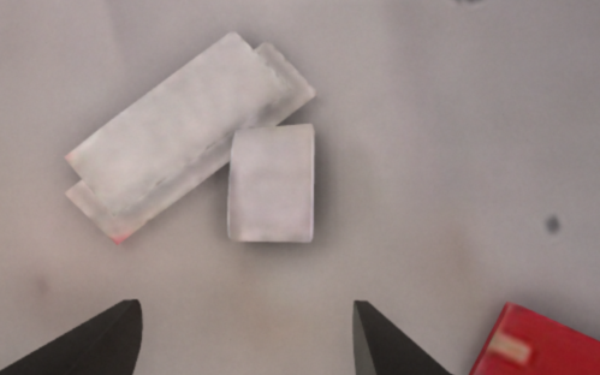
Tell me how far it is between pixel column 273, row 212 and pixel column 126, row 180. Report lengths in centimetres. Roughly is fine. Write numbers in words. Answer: three centimetres
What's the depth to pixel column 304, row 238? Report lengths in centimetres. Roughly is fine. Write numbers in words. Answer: twelve centimetres
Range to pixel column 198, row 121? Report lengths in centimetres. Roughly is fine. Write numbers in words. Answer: twelve centimetres
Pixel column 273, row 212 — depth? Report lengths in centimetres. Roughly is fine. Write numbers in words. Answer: twelve centimetres
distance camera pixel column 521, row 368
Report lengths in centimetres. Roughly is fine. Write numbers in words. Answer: twelve centimetres
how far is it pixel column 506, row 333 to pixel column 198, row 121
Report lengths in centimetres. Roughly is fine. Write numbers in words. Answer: seven centimetres
